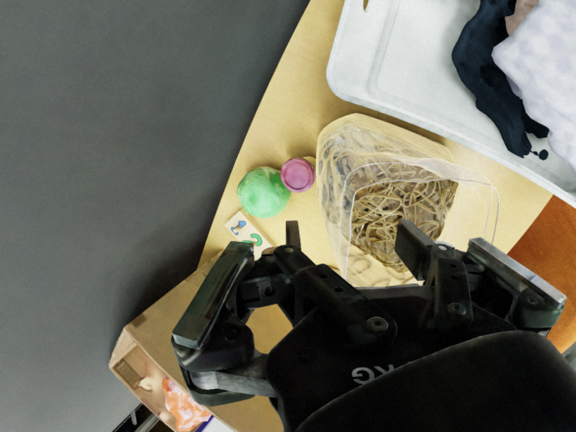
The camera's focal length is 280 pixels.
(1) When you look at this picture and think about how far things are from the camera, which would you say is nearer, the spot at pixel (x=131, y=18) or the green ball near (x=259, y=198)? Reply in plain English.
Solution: The spot at pixel (x=131, y=18).
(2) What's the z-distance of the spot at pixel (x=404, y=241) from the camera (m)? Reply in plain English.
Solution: About 0.151 m from the camera.
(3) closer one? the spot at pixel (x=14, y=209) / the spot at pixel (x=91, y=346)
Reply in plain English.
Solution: The spot at pixel (x=14, y=209) is closer to the camera.
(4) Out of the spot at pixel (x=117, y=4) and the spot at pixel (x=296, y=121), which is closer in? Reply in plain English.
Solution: The spot at pixel (x=117, y=4), it seems.
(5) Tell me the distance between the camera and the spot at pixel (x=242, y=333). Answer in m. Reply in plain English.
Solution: Estimated at 0.072 m.
